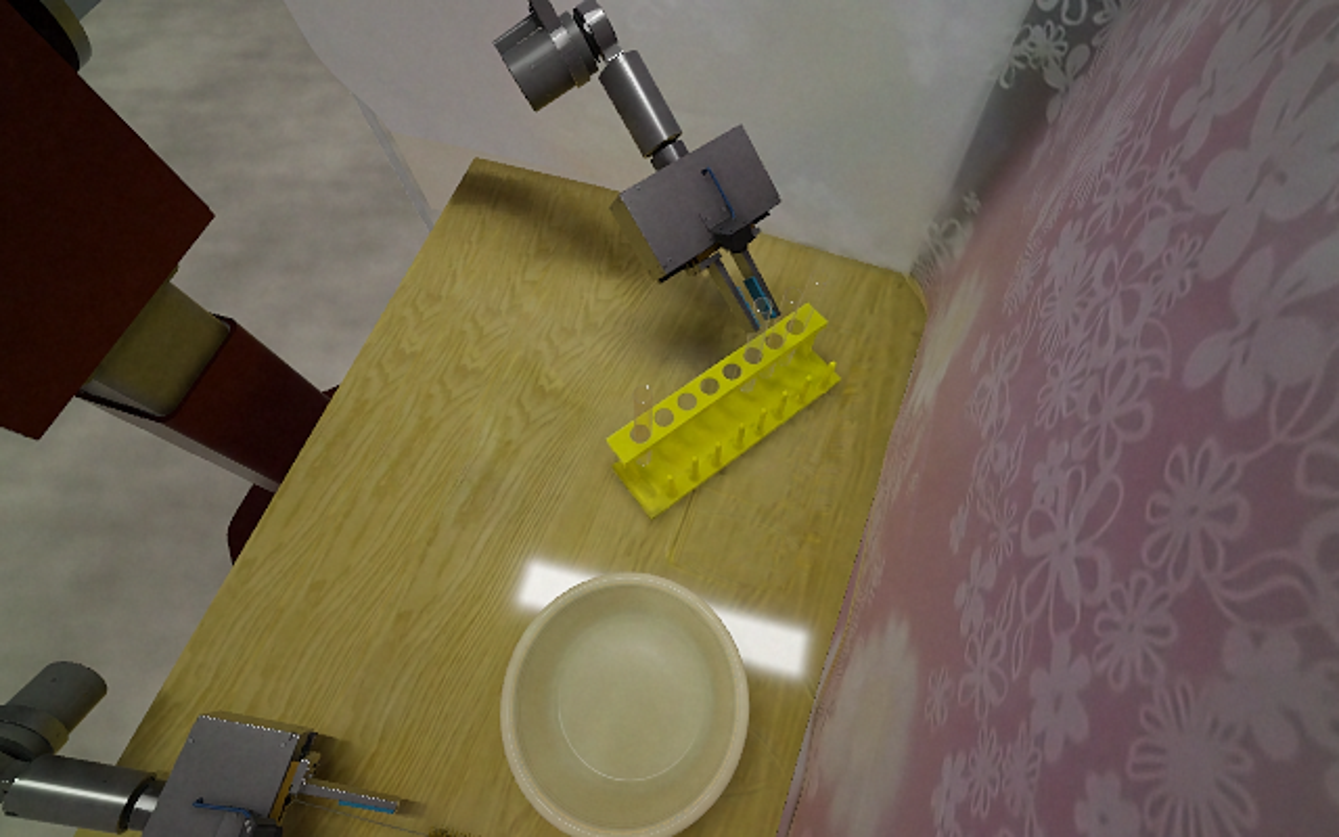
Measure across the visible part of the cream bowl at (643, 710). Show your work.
Actual size: about 22.7 cm
Opposite edges: (500, 704), (748, 704)
Size in pixels = 748 - 500 = 248 px
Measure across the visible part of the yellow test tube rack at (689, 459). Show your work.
Actual size: about 28.8 cm
Opposite edges: (623, 483), (813, 344)
Size in pixels = sqrt((813 - 623)^2 + (483 - 344)^2) = 235 px
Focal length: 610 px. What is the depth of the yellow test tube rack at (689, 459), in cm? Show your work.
Distance from the camera = focal length * actual size / size in pixels = 610 * 28.8 / 235 = 74.8 cm
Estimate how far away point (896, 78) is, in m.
0.601
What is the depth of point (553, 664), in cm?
62.8
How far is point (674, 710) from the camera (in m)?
0.620
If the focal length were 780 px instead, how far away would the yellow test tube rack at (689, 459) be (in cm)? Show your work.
Distance from the camera = focal length * actual size / size in pixels = 780 * 28.8 / 235 = 95.6 cm
